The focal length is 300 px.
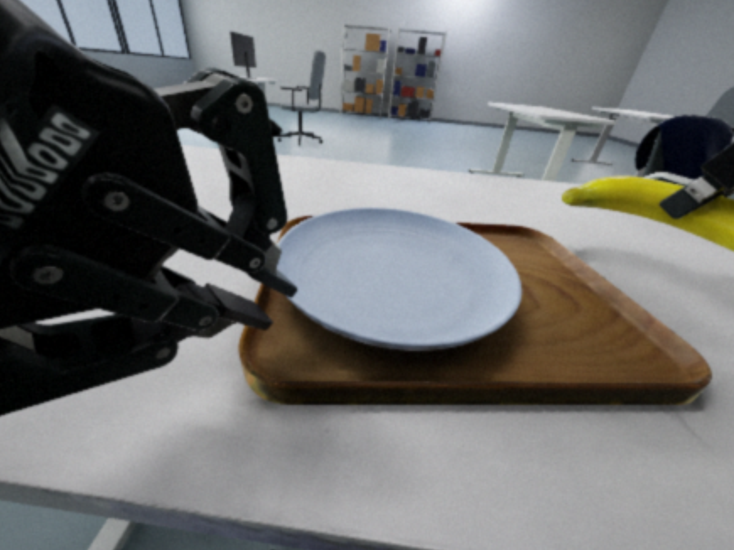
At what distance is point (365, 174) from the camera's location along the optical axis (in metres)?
0.546

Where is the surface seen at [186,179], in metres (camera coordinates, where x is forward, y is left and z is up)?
(0.093, 0.059, 0.032)

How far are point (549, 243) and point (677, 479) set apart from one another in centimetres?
23.8

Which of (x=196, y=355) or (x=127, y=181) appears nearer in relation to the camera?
(x=127, y=181)

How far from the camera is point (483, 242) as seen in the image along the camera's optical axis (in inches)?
11.14

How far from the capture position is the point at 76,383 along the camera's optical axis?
0.101 metres

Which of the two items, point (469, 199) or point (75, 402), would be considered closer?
point (75, 402)

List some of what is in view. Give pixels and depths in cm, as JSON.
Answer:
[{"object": "light blue plate", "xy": [409, 301], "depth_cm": 23.6}]

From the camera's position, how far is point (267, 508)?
0.132 metres

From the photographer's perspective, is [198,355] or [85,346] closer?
[85,346]

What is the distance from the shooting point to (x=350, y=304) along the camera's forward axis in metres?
0.226

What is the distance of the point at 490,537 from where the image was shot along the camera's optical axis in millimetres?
133

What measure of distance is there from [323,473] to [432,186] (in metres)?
0.472

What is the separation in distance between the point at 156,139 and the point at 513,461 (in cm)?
20.3

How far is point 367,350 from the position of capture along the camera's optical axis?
0.200 meters

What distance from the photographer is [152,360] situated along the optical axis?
118 mm

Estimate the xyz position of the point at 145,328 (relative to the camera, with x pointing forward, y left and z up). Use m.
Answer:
(0.121, 0.091, -0.021)
